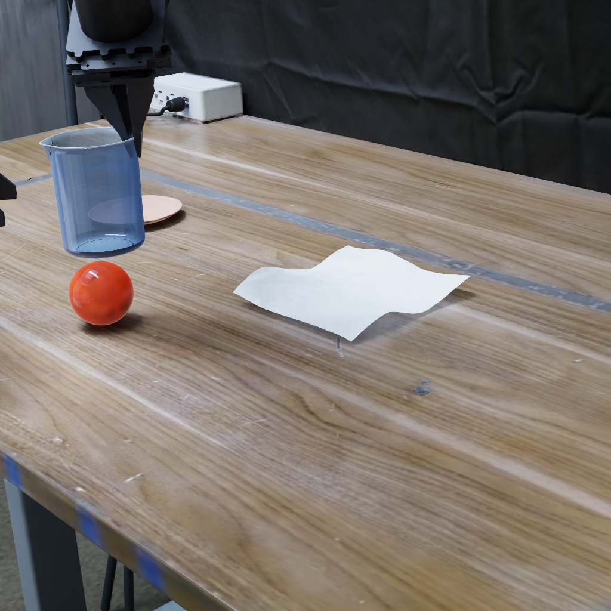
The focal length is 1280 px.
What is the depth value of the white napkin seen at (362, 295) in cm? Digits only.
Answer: 110.7
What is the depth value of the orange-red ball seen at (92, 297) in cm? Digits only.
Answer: 105.3
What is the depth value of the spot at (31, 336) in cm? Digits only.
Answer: 107.2
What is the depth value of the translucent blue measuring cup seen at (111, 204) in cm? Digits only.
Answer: 102.1
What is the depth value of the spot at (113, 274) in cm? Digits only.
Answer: 106.2
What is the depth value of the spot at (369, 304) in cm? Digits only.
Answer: 108.5
